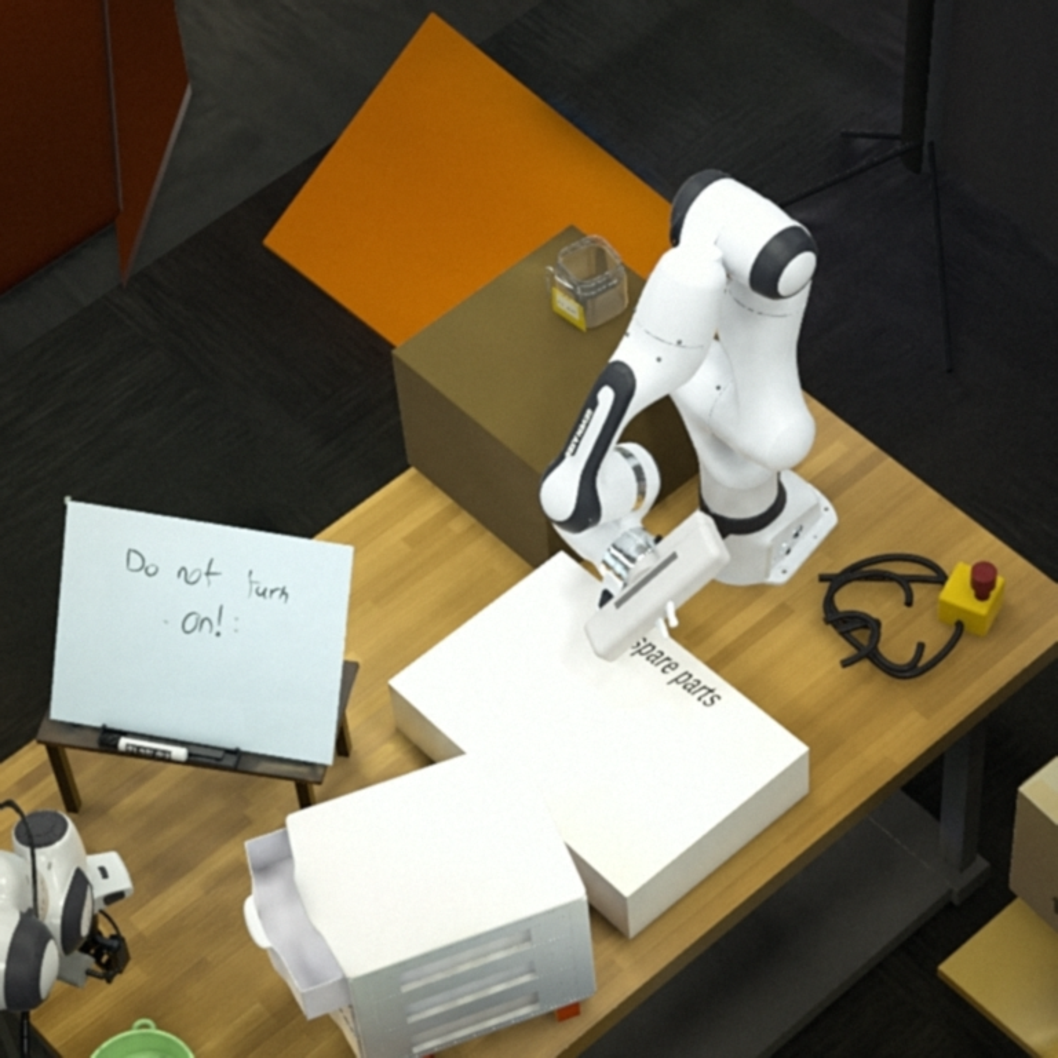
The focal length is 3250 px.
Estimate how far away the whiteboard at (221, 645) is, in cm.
456.4
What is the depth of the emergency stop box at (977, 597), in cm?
492.9
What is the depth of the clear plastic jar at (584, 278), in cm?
473.8
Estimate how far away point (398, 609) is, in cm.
479.2
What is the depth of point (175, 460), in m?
5.946
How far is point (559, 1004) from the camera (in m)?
4.294
